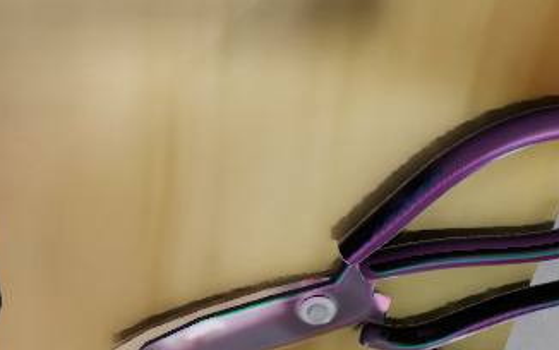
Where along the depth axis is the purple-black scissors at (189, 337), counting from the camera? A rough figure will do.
The camera sees the purple-black scissors at (189, 337) at a depth of 10 inches.
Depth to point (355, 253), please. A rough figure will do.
Seen from the camera, point (355, 253) lies at a depth of 9 inches.
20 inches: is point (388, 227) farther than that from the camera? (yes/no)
no
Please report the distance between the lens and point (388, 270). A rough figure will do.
Point (388, 270) appears at a camera distance of 10 inches.
